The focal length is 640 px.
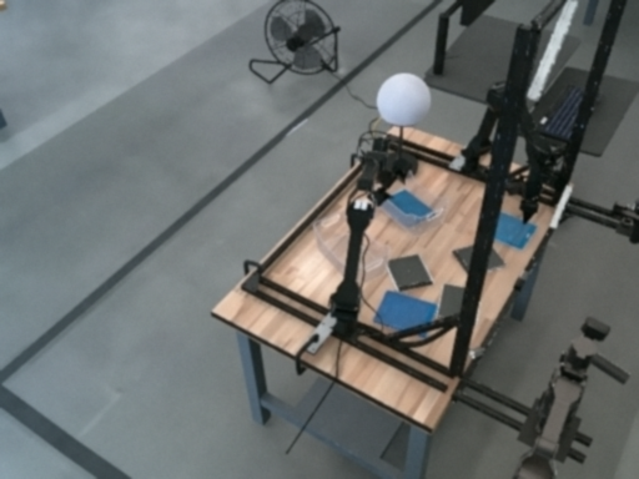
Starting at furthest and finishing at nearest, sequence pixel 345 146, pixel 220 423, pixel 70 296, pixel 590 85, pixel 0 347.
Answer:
1. pixel 345 146
2. pixel 70 296
3. pixel 0 347
4. pixel 220 423
5. pixel 590 85

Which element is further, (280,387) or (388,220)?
(280,387)

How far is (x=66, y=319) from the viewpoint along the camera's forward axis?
300.3cm

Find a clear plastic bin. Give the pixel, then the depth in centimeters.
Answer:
[428,198], 234.1 centimeters

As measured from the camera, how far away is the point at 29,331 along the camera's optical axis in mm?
2962

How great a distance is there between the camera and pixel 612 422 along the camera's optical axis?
8.376 ft

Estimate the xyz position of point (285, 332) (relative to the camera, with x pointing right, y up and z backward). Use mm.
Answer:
(-106, -288, -1982)

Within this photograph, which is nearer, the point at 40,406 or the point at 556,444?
the point at 556,444

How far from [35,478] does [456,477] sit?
1605 millimetres

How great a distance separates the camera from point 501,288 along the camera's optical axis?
82.08 inches

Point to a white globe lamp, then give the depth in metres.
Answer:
(407, 89), 2.240 metres

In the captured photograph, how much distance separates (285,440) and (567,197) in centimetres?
141.1

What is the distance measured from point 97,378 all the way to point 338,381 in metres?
1.378

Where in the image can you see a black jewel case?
(404, 270)

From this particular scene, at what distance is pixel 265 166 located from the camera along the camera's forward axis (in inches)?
149.50

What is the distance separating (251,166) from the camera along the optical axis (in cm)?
380.0

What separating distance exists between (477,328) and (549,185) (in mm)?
543

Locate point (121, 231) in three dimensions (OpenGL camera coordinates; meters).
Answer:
(-1.061, 0.044, -3.429)

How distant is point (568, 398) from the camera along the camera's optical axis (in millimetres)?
1535

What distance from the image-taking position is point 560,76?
3065 mm
